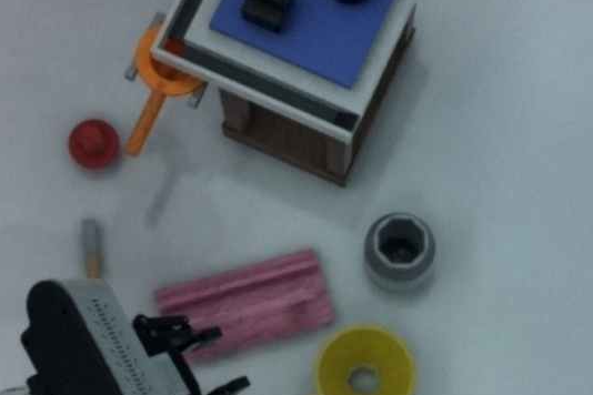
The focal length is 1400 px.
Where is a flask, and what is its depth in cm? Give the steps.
Position in the image: (411, 237)
Opposite edges: (364, 241), (431, 264)
Apparent size = √((431 - 364)² + (264 - 241)²) = 71 px
Physical size ≈ 5.2 cm
Distance from the camera = focal length × physical size / apparent size = 1400 × 5.2 / 71 = 102.5 cm
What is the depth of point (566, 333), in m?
1.06
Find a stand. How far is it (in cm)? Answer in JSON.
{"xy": [315, 122], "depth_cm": 93.5}
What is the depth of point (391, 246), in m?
1.06
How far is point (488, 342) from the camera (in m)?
1.06
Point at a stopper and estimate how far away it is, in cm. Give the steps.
Position in the image: (88, 145)
Opposite edges: (86, 120), (102, 168)
Apparent size = √((102 - 86)² + (168 - 120)²) = 51 px
Physical size ≈ 3.9 cm
Distance from the camera = focal length × physical size / apparent size = 1400 × 3.9 / 51 = 107.1 cm
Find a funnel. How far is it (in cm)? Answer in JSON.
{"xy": [399, 358], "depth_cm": 101.4}
